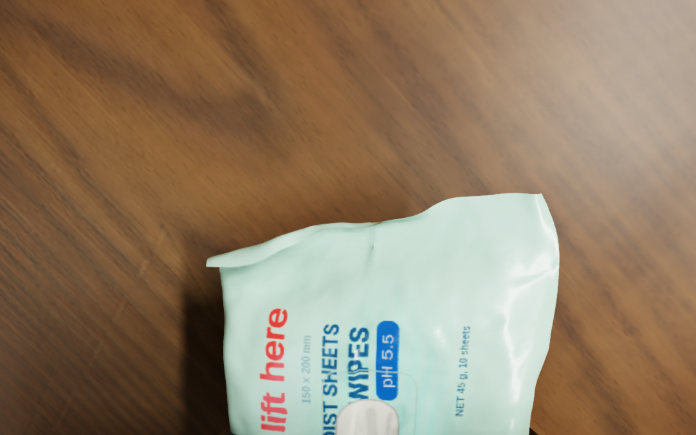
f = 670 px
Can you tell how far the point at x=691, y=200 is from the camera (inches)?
8 inches
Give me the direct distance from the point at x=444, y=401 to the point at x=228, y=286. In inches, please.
2 inches
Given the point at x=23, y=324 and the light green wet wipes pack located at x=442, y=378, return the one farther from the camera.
the point at x=23, y=324
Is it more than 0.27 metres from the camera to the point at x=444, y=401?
nope
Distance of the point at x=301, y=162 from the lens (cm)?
21 centimetres
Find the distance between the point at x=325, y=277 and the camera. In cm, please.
16 centimetres
